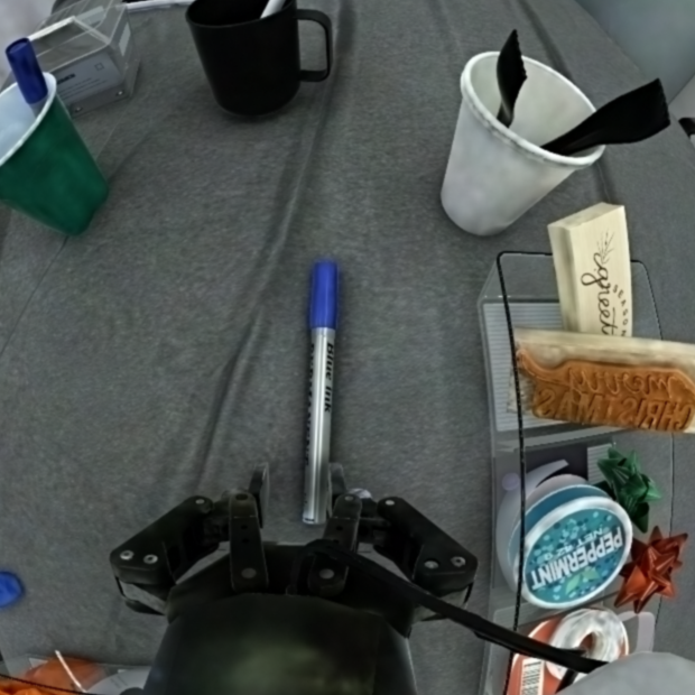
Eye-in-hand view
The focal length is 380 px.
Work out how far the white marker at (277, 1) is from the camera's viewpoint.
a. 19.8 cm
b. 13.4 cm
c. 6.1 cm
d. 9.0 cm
a
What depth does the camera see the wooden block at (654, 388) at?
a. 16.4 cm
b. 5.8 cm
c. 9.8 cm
a
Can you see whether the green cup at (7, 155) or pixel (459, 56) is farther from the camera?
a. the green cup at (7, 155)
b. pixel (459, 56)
b
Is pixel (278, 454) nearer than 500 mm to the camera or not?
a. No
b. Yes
b
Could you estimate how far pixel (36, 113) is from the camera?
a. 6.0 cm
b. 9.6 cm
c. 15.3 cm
c
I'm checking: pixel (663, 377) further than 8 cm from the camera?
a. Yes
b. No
a
